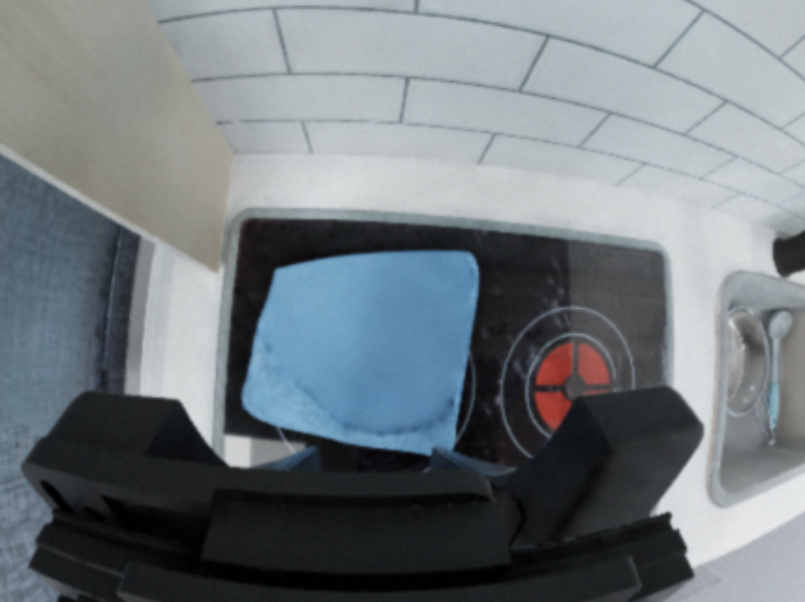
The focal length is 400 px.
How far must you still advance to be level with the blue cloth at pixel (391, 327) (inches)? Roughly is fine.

Approximately 2 inches

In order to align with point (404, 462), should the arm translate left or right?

Right

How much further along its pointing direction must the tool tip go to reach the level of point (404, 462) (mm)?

Approximately 25 millimeters

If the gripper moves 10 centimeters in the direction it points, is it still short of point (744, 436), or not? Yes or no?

No

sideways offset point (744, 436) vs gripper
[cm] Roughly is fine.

38 centimeters right

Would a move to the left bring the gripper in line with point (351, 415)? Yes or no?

Yes

